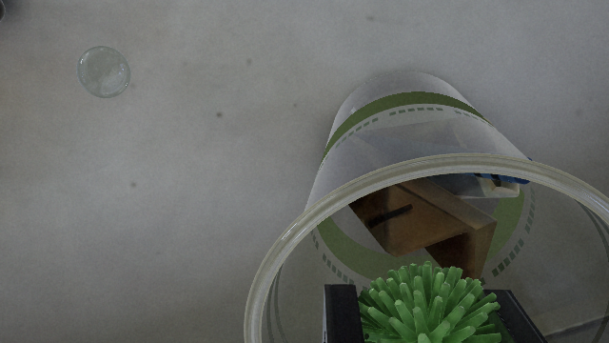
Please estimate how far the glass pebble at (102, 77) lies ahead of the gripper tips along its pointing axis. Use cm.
approx. 9.0cm
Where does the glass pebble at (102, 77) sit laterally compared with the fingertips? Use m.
0.097m to the left
